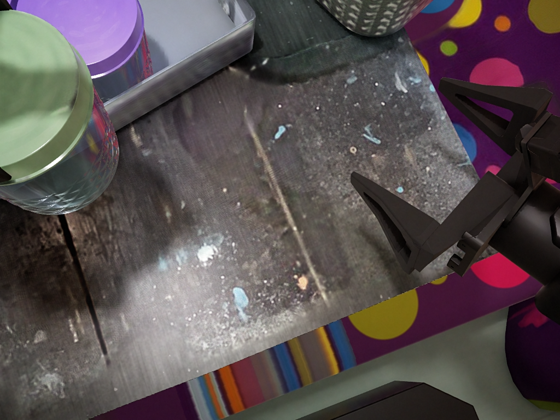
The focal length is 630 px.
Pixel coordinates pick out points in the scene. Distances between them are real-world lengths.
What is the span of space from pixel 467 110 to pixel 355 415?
673 millimetres

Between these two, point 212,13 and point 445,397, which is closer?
point 212,13

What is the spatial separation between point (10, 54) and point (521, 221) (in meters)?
0.32

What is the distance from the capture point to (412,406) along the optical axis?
1017 millimetres

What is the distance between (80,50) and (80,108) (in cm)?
17.0

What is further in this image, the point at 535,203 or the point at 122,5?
the point at 122,5

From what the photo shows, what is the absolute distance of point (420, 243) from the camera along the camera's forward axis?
392 mm

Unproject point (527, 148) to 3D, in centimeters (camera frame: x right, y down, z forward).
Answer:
(13.5, -3.4, 34.3)

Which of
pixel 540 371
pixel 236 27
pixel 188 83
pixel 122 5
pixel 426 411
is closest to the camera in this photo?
pixel 122 5

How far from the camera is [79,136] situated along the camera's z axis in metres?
0.34

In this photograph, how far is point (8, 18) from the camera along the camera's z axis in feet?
1.10

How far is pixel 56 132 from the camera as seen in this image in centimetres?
31.8

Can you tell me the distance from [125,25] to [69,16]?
0.144 feet

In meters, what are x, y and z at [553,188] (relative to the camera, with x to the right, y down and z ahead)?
(0.178, -0.014, 0.410)

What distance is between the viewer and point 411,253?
41.1cm

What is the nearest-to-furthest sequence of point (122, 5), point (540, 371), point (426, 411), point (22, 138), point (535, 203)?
point (22, 138), point (535, 203), point (122, 5), point (426, 411), point (540, 371)

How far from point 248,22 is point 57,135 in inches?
11.29

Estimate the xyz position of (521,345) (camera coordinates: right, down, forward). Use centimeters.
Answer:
(47.2, 26.5, 122.7)

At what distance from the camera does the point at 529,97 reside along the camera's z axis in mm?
426

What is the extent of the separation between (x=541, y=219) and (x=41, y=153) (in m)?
0.30

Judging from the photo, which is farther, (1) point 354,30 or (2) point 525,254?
(1) point 354,30

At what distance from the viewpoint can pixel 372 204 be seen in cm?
44.6

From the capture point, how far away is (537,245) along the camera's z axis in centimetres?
39.8
